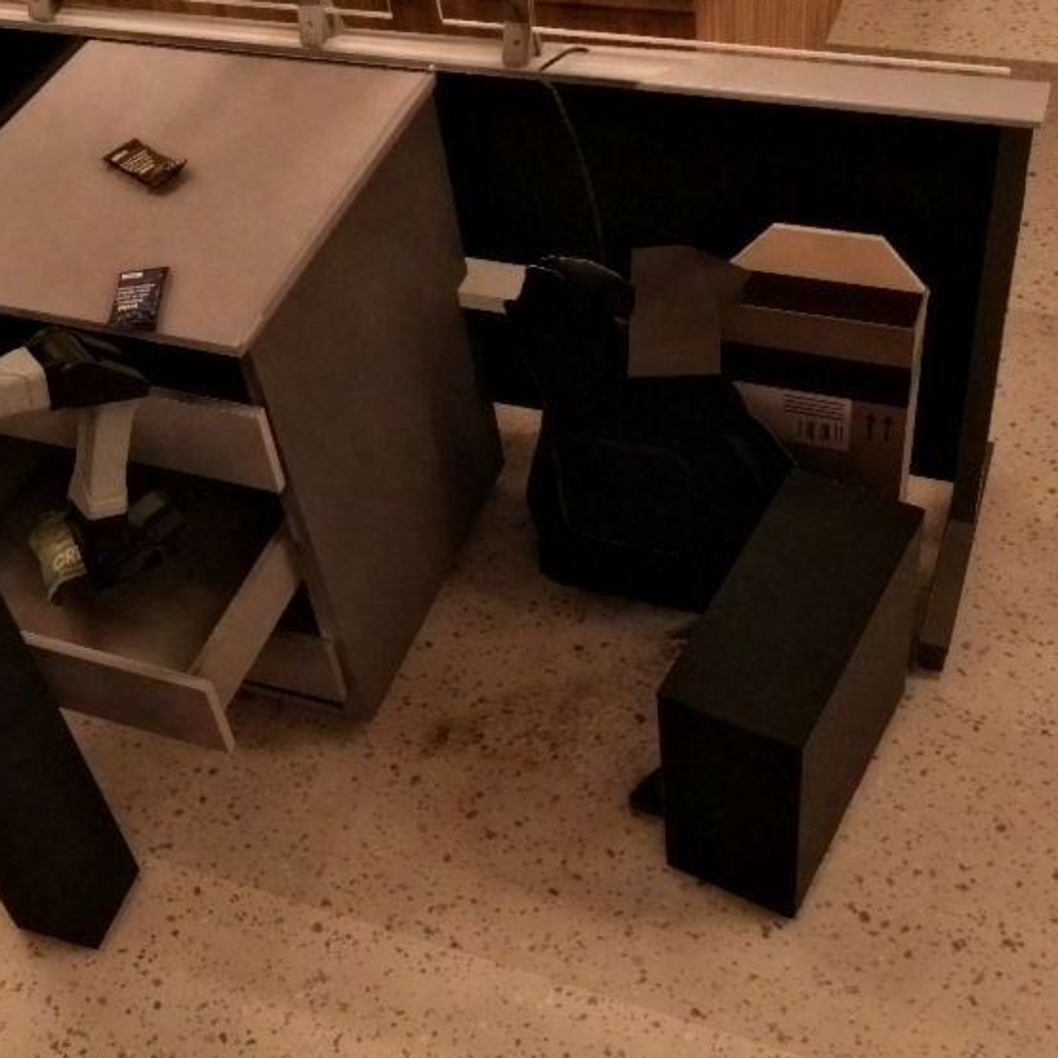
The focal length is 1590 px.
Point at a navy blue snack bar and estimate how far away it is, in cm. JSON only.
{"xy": [124, 315], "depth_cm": 200.6}
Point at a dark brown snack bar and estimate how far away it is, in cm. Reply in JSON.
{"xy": [142, 157], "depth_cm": 226.6}
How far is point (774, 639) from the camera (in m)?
2.087
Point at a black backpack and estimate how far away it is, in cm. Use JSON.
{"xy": [750, 506], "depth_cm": 244.0}
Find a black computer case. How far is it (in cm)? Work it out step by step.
Location: (809, 582)
Opposite edges: (692, 874), (876, 494)
Span in pixels = √((876 - 692)² + (874 - 494)²) = 422 px
Real span ≈ 60.6 cm
Depth = focal length × real span / span in pixels = 1590 × 60.6 / 422 = 228.3 cm
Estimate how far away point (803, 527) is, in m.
2.218
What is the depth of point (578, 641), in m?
2.661
